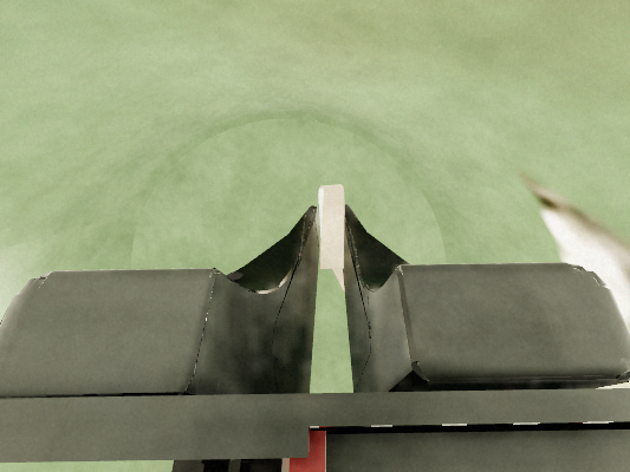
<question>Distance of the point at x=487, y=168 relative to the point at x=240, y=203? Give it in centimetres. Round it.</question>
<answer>12 centimetres</answer>
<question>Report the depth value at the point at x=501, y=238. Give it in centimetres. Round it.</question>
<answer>14 centimetres</answer>
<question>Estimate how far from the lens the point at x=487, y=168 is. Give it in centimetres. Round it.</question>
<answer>12 centimetres</answer>
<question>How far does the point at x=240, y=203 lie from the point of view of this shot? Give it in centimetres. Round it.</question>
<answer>19 centimetres</answer>
